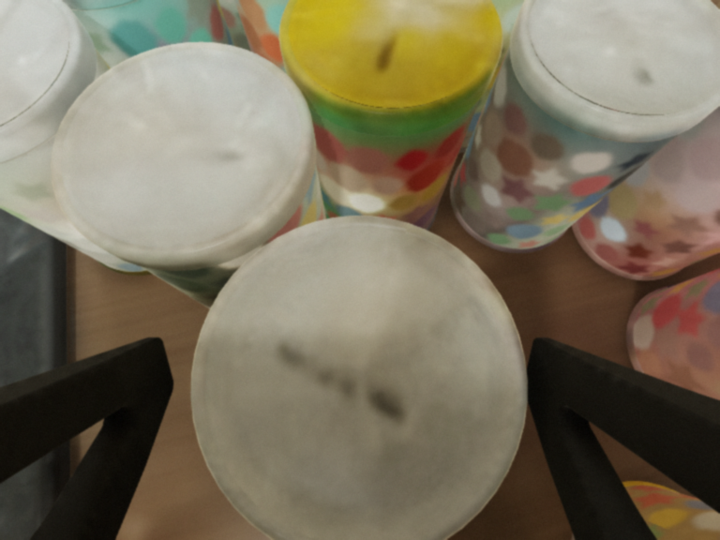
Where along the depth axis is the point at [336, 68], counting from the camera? 0.102 m
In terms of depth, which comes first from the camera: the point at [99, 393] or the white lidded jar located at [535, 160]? The point at [99, 393]
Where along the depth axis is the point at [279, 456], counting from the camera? 0.066 m
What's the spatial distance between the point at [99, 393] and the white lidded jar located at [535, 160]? 0.133 m
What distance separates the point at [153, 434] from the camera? 0.080 m
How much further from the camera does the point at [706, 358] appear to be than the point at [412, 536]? 0.072 m
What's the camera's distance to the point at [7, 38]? 0.106 m
